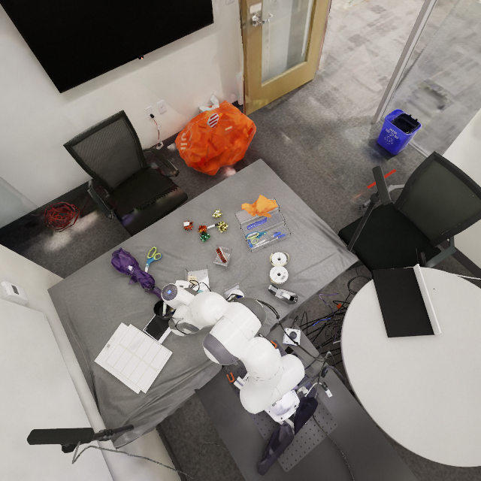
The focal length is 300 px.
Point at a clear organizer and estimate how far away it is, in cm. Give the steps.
Pixel: (245, 216)
Edge pixels: (242, 233), (283, 215)
Size in pixels = √((283 - 242)² + (233 - 215)²) = 45 px
Actual size ≈ 26.5 cm
Depth = focal length × actual size / size in pixels = 300 × 26.5 / 45 = 176.7 cm
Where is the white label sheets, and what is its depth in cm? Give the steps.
Pixel: (133, 353)
Edge pixels: (117, 342), (159, 373)
Size in pixels = √((159 - 117)² + (373 - 342)²) = 52 px
Actual size ≈ 27.8 cm
Depth = focal length × actual size / size in pixels = 300 × 27.8 / 52 = 160.4 cm
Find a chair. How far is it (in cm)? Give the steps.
Pixel: (115, 166)
Edge pixels: (91, 197), (156, 149)
Size in pixels = √((156 - 91)² + (197 - 149)²) = 81 px
Actual size ≈ 57.3 cm
Depth = focal length × actual size / size in pixels = 300 × 57.3 / 81 = 212.2 cm
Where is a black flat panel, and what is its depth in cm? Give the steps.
Pixel: (412, 298)
Edge pixels: (397, 268), (414, 336)
Size in pixels = √((414 - 397)² + (336 - 268)²) = 70 px
Actual size ≈ 35.9 cm
Depth = focal length × actual size / size in pixels = 300 × 35.9 / 70 = 153.9 cm
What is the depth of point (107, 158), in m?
2.14
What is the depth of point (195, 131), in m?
2.73
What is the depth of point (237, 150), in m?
2.71
